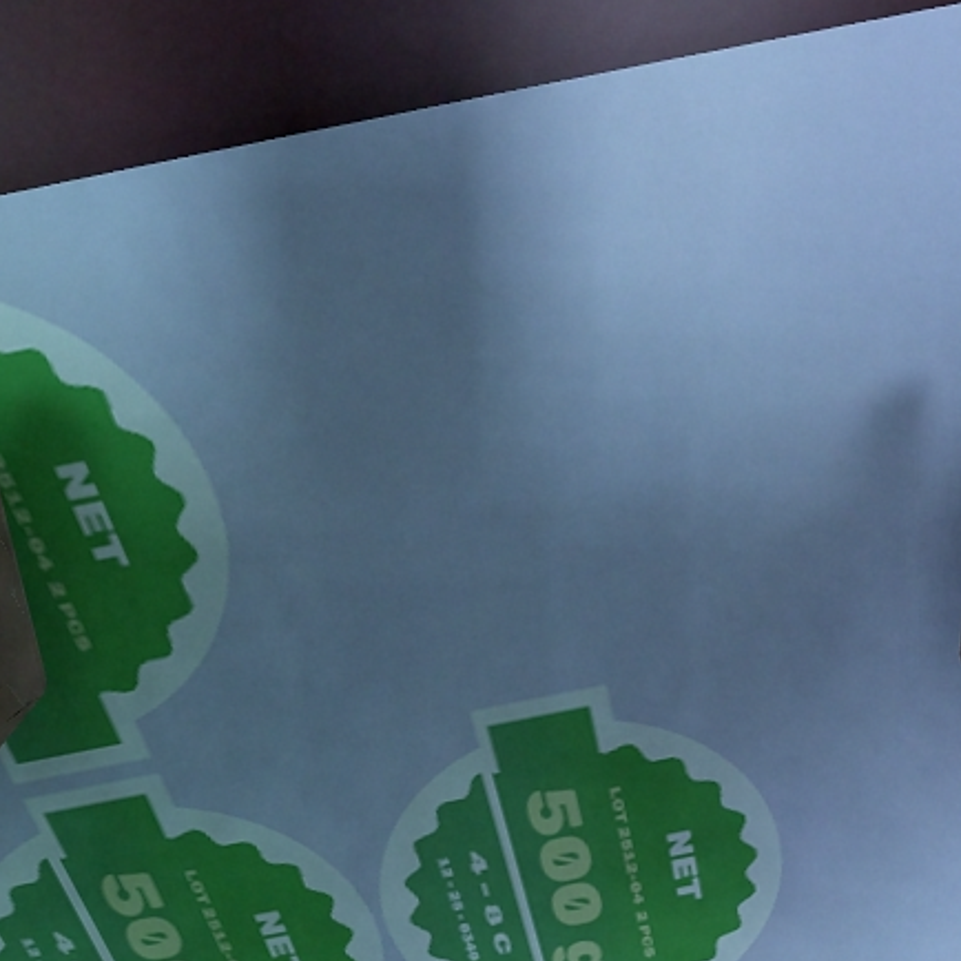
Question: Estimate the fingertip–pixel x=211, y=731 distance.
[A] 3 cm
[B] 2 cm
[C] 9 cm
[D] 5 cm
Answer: D

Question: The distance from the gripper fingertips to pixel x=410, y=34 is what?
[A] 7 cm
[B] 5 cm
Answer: B

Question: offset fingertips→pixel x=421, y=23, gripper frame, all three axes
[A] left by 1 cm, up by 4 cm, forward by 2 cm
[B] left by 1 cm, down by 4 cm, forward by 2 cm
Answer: A

